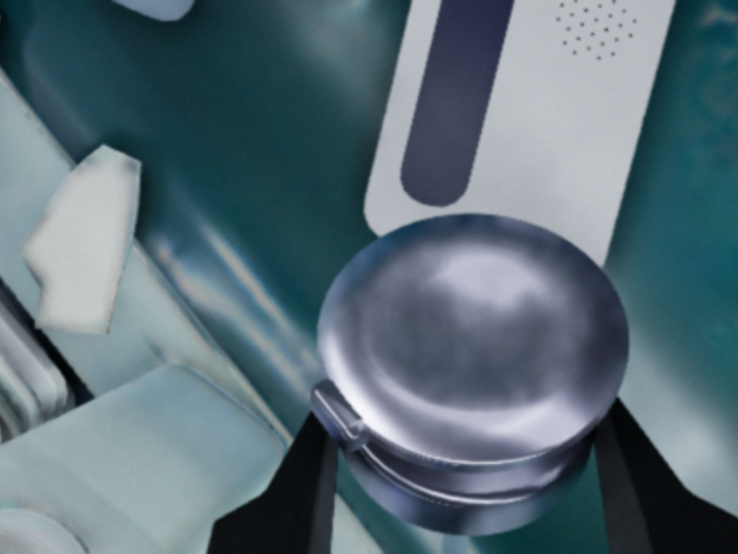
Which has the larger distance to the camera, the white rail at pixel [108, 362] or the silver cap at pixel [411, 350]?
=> The white rail
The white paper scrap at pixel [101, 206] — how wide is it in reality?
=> ~0.035 m
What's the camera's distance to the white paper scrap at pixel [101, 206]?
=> ~0.292 m
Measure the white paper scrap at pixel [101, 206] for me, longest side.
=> ~0.066 m
